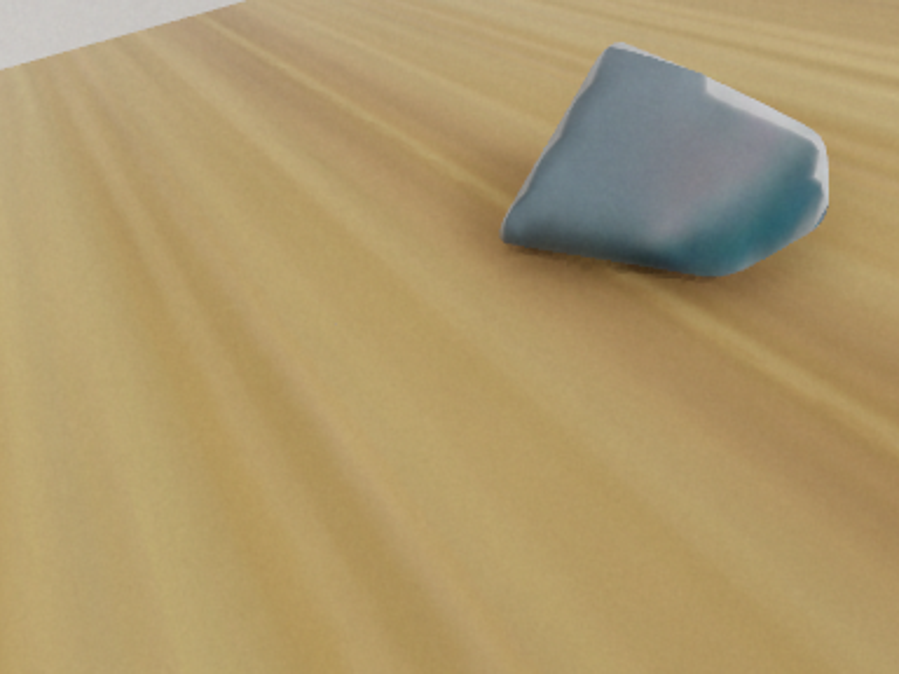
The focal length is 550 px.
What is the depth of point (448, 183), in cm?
11.4
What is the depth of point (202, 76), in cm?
17.9
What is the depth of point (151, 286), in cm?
10.0
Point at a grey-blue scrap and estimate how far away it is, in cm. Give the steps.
Position in the image: (703, 183)
Edges: (553, 133), (783, 248)
Size in the image = √((783 - 553)² + (248 - 133)²) = 257 px
Physical size ≈ 3.8 cm
Depth = focal length × physical size / size in the image = 550 × 3.8 / 257 = 8.1 cm
